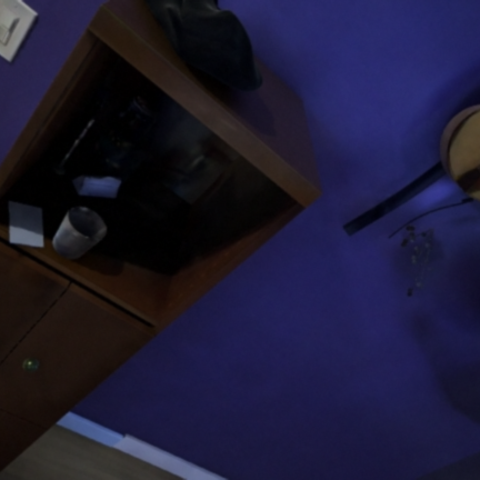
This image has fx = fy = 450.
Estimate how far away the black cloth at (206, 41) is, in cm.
55.0
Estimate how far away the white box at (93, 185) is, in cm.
89.0
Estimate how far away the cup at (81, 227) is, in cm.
71.2
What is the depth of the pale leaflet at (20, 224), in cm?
69.5
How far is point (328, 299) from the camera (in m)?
1.315
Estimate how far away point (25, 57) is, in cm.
93.0
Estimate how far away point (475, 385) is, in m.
1.537
